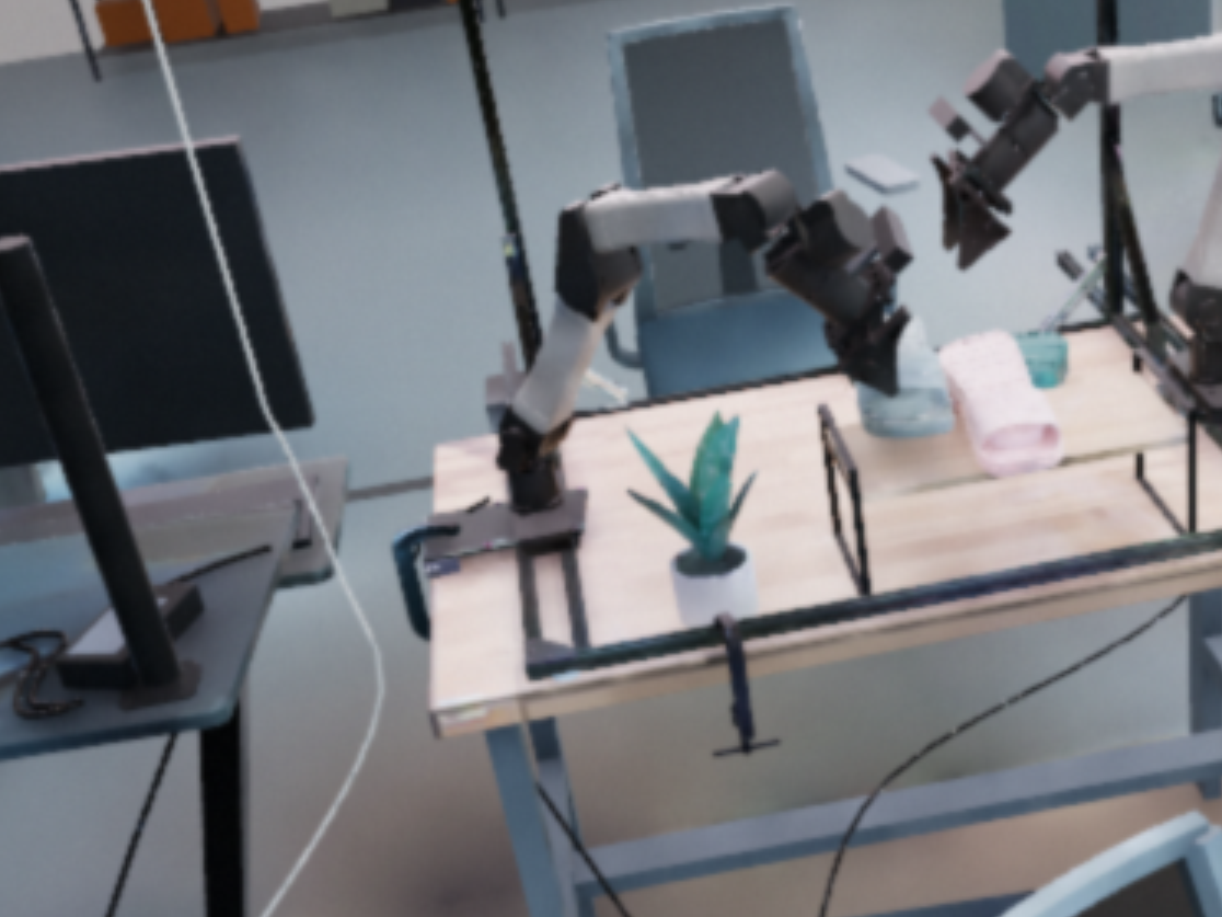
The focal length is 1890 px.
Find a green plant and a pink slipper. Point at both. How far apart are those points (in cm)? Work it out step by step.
Green plant: at (717, 563), depth: about 219.6 cm
Pink slipper: at (1010, 402), depth: about 216.2 cm
Gap in the image plane: about 38.3 cm
Depth gap = 219.6 - 216.2 = 3.4 cm
Straight-line distance = sqrt(gap in the image plane^2 + depth gap^2) = sqrt(38.3^2 + 3.4^2) = 38.5 cm
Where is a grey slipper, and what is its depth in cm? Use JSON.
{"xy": [941, 415], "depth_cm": 214.8}
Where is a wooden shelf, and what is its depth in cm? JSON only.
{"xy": [1131, 402], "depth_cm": 226.9}
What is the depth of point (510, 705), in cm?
214.0
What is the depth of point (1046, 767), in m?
2.853
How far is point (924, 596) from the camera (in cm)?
219.3
